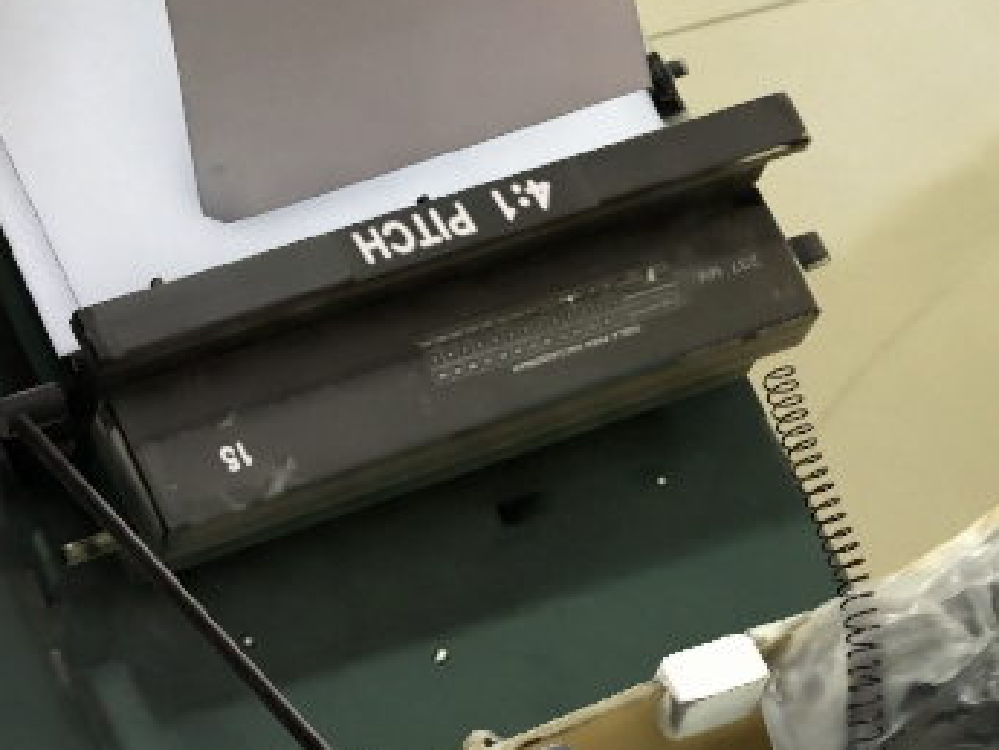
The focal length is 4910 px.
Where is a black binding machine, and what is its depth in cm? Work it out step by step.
Location: (282, 369)
Edges: (153, 582), (824, 245)
Apparent span = sqrt((824 - 153)^2 + (582 - 245)^2) = 751 px
Actual span ≈ 36.9 cm
Distance = focal length * actual span / apparent span = 4910 * 36.9 / 751 = 241.3 cm
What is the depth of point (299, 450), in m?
2.232
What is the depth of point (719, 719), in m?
2.031
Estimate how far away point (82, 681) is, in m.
2.234
